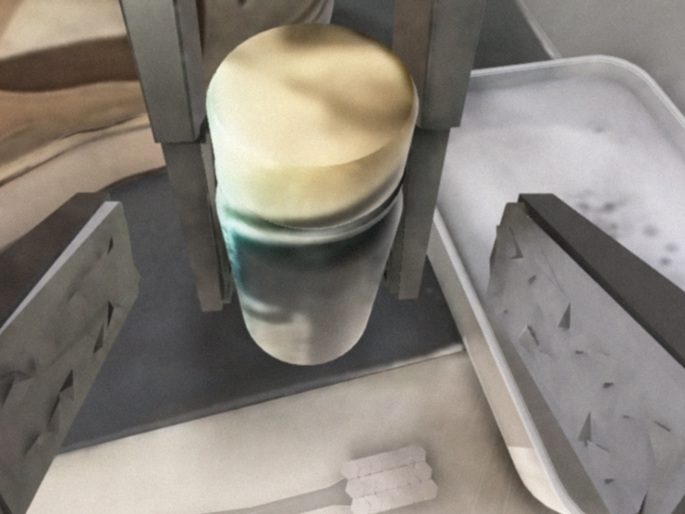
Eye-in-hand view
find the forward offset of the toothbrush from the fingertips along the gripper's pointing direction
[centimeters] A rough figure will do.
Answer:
~4 cm
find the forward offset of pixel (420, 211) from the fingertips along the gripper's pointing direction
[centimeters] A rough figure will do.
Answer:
~3 cm
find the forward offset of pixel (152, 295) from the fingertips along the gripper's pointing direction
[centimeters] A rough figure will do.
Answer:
~11 cm
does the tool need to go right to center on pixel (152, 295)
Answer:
no
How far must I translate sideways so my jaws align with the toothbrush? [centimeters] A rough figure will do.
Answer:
2 cm right
